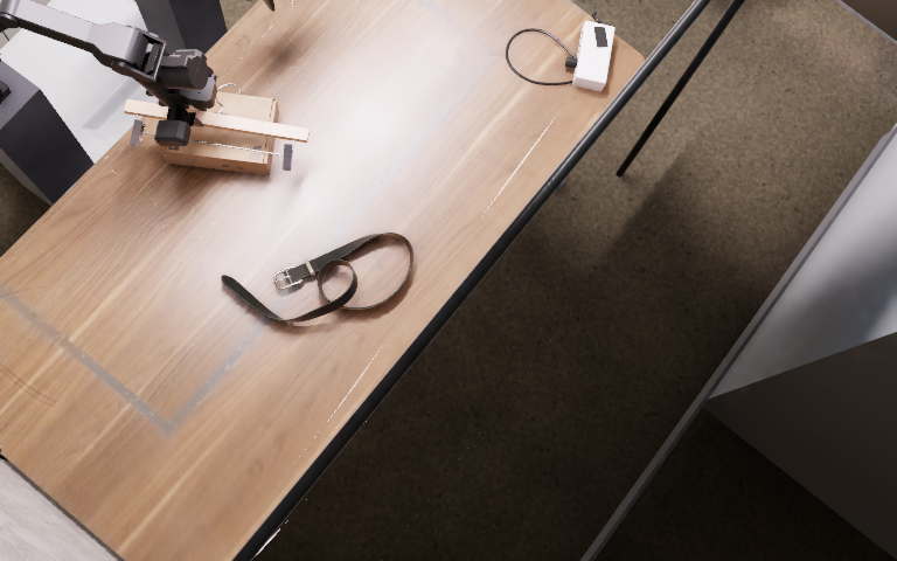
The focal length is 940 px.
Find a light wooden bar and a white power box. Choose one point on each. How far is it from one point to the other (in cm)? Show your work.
Light wooden bar: pixel (293, 133), depth ≈ 182.7 cm
White power box: pixel (595, 59), depth ≈ 200.7 cm
Gap in the image plane ≈ 64.3 cm
Depth gap = 200.7 - 182.7 = 18.0 cm
Total distance = sqrt(gap in the image plane^2 + depth gap^2) = sqrt(64.3^2 + 18.0^2) = 66.8 cm
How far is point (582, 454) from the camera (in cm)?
269.3
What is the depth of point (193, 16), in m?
2.28
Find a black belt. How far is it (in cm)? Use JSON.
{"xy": [296, 275], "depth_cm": 186.0}
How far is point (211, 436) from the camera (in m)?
1.78
